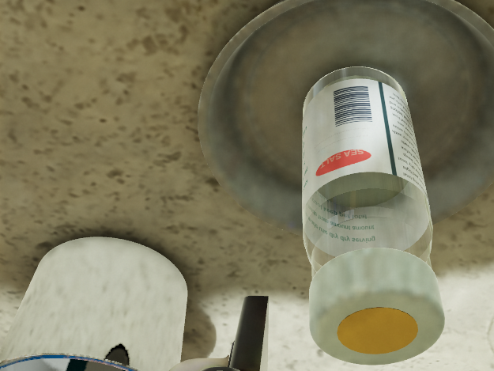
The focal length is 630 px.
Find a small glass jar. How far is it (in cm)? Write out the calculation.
Location: (345, 153)
Edges: (302, 175), (421, 165)
Span in the image = √((421 − 302)² + (175 − 165)²) = 119 px
True span ≈ 4.4 cm
Depth = focal length × true span / span in the image = 630 × 4.4 / 119 = 23.3 cm
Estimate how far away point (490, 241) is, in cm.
35.1
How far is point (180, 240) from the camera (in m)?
0.349
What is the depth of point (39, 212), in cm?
33.4
